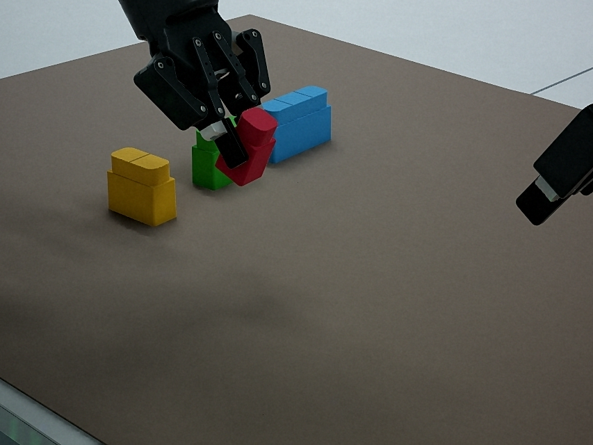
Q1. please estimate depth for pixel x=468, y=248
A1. Looks like 1.146 metres.

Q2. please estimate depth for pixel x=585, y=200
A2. Looks like 1.243 metres.

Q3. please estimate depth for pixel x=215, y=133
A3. Looks like 1.026 metres.

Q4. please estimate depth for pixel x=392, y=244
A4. Looks like 1.152 metres.

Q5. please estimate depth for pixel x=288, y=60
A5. Looks like 1.628 metres.

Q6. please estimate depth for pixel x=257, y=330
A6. Looks like 1.010 metres.

